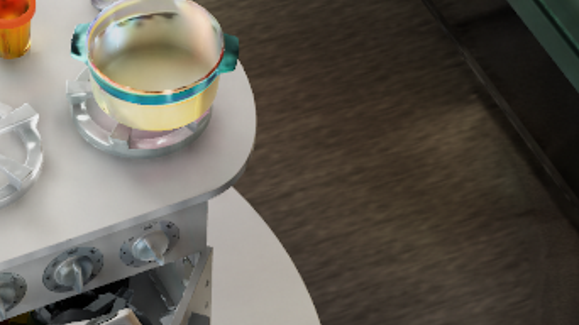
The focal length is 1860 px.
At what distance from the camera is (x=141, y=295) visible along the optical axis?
1.880 meters

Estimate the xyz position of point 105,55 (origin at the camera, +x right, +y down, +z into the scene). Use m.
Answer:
(-0.171, -0.100, 1.725)

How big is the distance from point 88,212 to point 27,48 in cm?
21.1

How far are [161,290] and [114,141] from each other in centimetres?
25.6

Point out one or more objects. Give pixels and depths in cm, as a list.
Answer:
- orange cup [9, 2]: 176.6 cm
- yellow pot [173, 53]: 174.2 cm

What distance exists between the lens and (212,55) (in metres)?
1.716

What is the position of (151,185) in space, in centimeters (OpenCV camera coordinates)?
(-12.4, 2.1, 167.1)

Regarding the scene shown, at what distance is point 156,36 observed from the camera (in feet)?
5.718

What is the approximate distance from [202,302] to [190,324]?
55mm

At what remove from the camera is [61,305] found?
1739 millimetres

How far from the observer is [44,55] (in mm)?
1773

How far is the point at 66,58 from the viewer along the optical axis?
1.771 m

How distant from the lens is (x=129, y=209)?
5.416ft

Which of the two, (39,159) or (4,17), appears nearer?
(39,159)

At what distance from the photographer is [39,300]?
1675mm

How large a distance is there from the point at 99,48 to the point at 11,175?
0.154 meters
